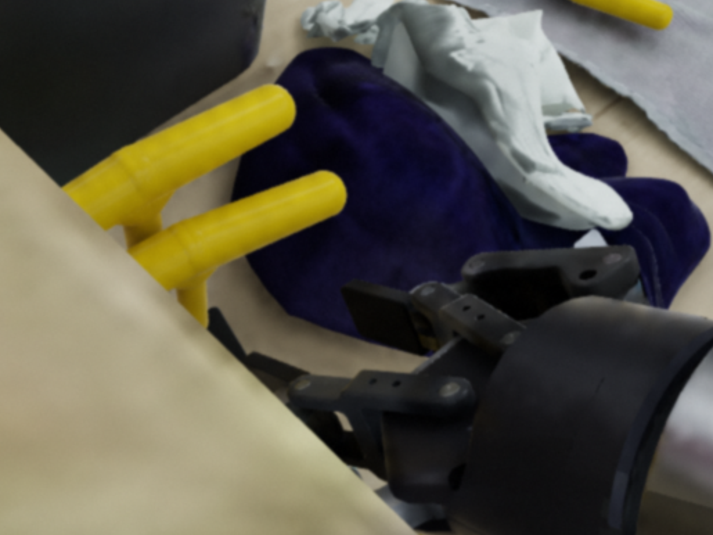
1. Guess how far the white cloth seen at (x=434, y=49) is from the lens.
20.1 inches
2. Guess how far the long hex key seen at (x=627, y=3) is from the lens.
26.9 inches
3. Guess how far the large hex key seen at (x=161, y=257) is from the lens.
13.2 inches
